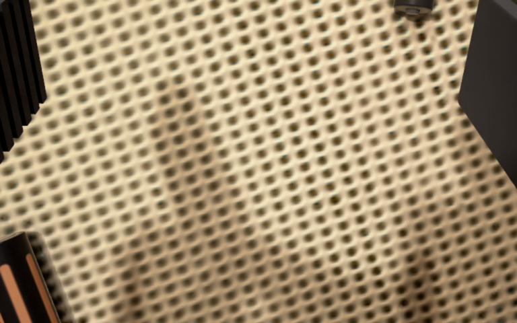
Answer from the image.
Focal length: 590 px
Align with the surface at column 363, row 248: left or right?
right
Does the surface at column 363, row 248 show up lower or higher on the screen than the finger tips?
lower
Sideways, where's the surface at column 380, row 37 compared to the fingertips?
0.04 metres to the right
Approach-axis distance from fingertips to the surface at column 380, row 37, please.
0.05 metres
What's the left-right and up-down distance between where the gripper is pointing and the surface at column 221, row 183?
0.01 metres to the left and 0.06 metres down
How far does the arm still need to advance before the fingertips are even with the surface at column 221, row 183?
0.03 metres
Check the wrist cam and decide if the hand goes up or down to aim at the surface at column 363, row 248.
down
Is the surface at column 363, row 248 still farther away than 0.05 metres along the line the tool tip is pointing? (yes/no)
no
